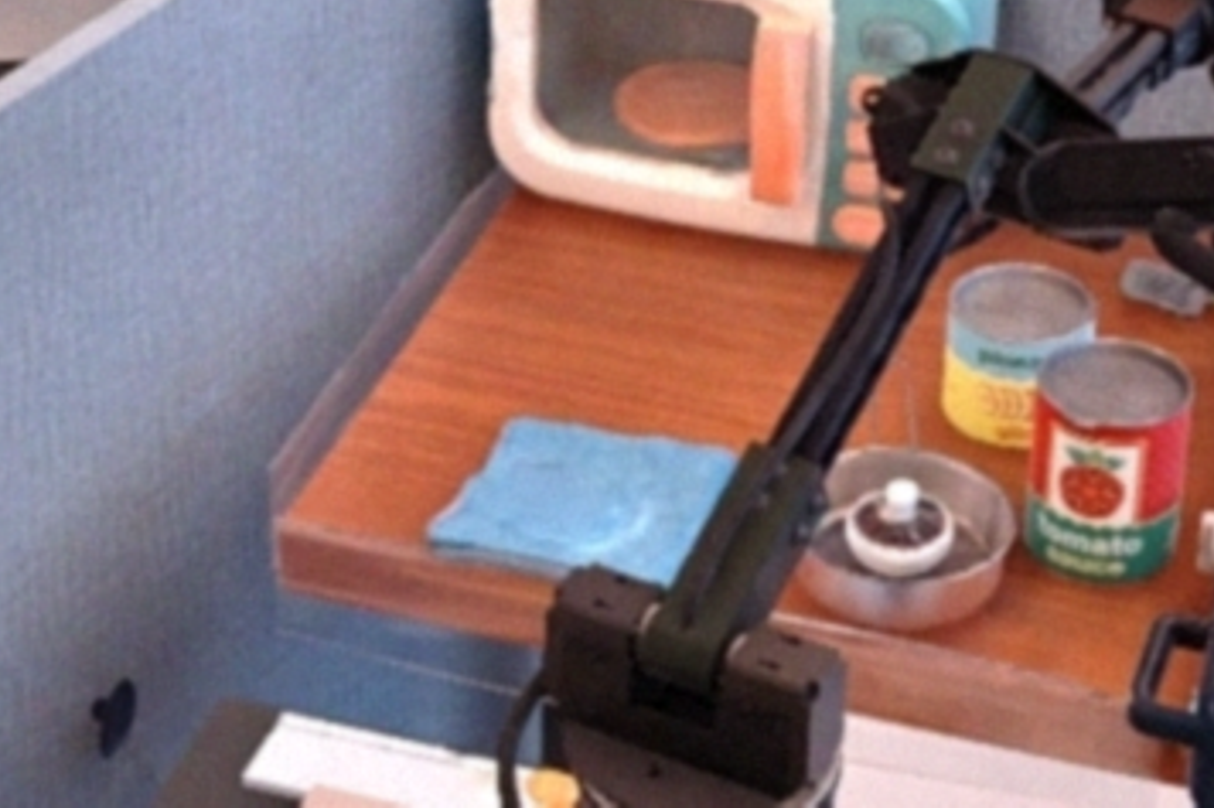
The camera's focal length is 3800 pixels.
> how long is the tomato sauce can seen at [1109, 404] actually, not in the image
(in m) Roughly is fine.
0.1 metres, roughly.
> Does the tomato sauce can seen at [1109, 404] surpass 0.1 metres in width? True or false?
False
